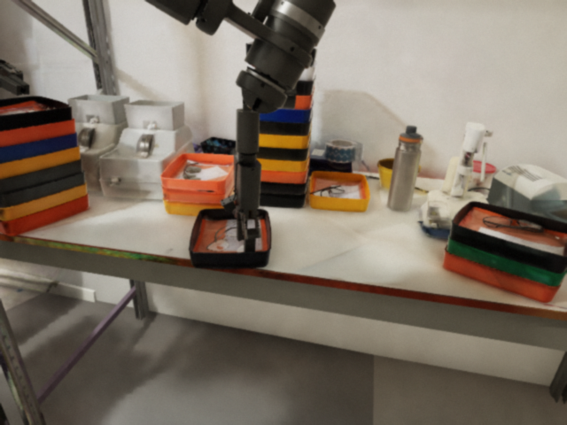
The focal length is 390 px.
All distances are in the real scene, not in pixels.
How far would I have to move to get from the spot at pixel (28, 197) to the spot at pixel (473, 350) in a straight line?
About 1.77 m

Checking: how far is the spot at pixel (189, 308) from the spot at pixel (344, 155)?
About 1.17 m

What distance is the spot at pixel (189, 308) from the camera at?
About 1.97 m

How much distance separates the camera from the spot at pixel (473, 350)?
About 1.72 m

